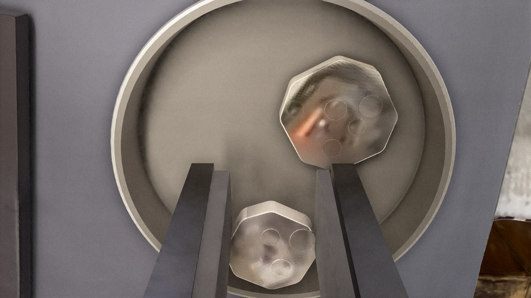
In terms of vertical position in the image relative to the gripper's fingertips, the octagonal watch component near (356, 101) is further up.
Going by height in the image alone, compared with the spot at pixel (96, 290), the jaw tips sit higher.
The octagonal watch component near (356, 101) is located 2.7 centimetres from the end effector's fingertips.
